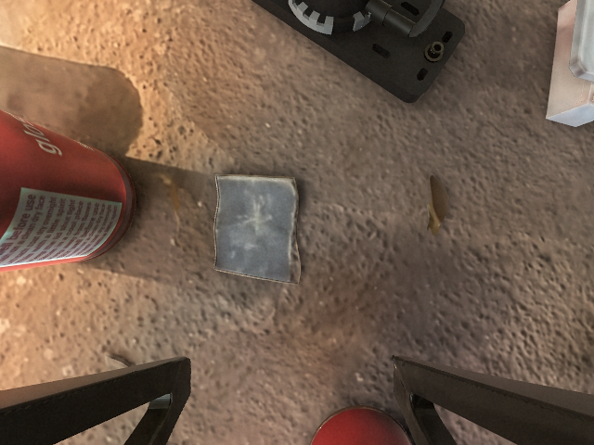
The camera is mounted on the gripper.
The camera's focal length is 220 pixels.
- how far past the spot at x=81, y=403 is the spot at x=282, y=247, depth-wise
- approximately 12.5 cm
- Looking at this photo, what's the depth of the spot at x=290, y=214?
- approximately 16.7 cm
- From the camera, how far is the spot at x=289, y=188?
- approximately 16.5 cm
